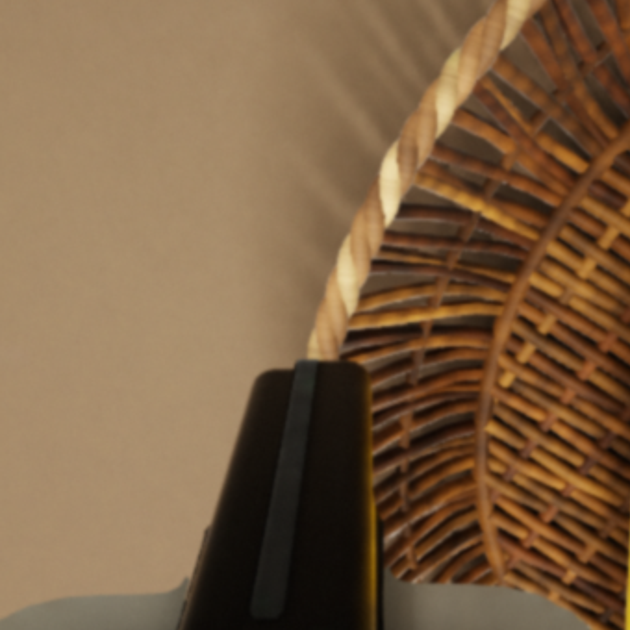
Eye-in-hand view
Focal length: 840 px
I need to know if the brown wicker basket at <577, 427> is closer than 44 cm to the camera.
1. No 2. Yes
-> 2. Yes
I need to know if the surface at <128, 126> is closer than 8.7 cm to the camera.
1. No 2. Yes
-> 1. No
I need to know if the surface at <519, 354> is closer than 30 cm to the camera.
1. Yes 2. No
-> 1. Yes
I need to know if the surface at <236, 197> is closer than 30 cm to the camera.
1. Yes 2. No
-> 1. Yes
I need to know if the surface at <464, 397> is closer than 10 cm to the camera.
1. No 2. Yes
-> 1. No
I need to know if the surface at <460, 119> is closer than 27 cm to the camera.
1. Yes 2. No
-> 1. Yes
